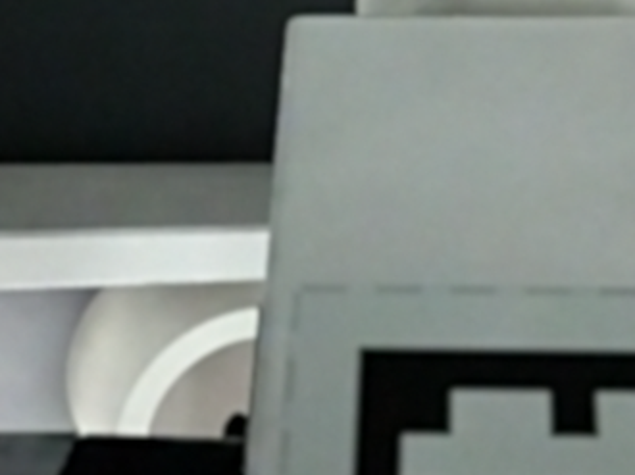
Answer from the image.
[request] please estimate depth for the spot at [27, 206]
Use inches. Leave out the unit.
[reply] 6.3
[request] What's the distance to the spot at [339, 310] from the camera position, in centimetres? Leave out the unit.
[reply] 7.6
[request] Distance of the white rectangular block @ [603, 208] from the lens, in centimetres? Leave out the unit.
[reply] 7.8
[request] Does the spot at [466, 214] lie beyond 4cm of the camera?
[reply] yes
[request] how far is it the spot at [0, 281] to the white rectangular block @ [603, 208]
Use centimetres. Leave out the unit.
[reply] 8.6
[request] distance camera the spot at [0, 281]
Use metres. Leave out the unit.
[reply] 0.150
